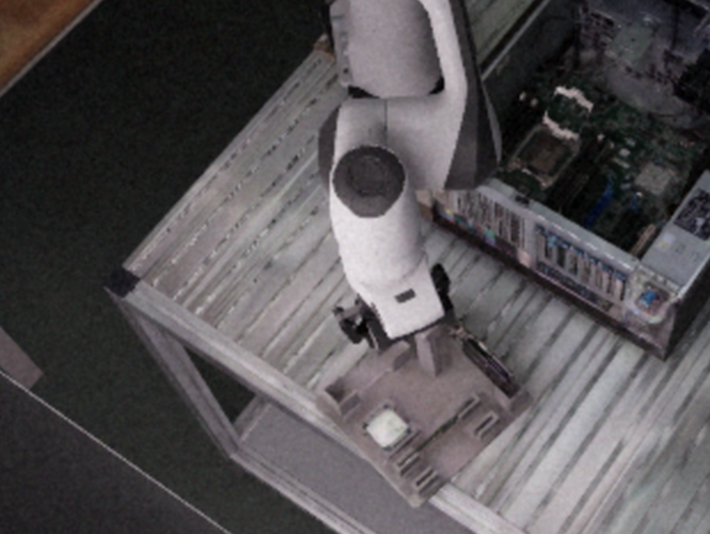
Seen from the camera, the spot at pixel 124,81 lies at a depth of 3.00 metres.
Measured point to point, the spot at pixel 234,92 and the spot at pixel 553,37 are 1.27 metres apart.
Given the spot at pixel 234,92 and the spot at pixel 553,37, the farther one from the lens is the spot at pixel 234,92.
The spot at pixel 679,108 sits 1.78 metres from the camera.
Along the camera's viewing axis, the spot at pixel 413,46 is 1.74 metres out.
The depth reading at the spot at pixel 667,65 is 1.76 metres.
